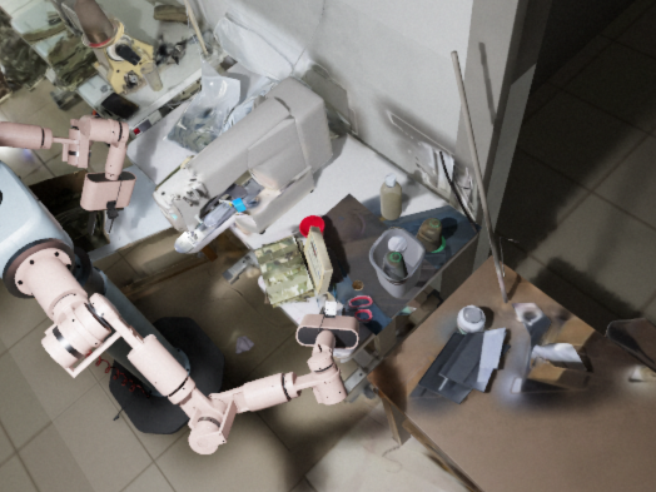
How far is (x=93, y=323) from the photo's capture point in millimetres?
1176

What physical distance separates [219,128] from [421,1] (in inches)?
35.89

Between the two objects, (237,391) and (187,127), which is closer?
(237,391)

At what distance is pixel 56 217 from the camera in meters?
2.198

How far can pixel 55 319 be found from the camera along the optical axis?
3.950 feet

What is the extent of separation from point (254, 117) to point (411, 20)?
0.486 metres

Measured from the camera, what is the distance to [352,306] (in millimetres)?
1686

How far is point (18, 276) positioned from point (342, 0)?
1.083m

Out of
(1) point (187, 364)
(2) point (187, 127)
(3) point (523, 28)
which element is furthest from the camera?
(1) point (187, 364)

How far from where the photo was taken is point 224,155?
1.568 m

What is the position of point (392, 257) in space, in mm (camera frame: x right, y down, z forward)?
(174, 30, 1616)

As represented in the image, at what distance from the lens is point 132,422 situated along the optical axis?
2.273 metres

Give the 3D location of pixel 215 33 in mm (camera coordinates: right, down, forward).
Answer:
(-435, -828, 2220)

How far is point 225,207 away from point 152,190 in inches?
26.81

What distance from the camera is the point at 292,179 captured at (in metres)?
1.801

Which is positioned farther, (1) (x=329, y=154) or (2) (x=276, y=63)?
(2) (x=276, y=63)

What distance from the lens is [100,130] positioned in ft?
4.812
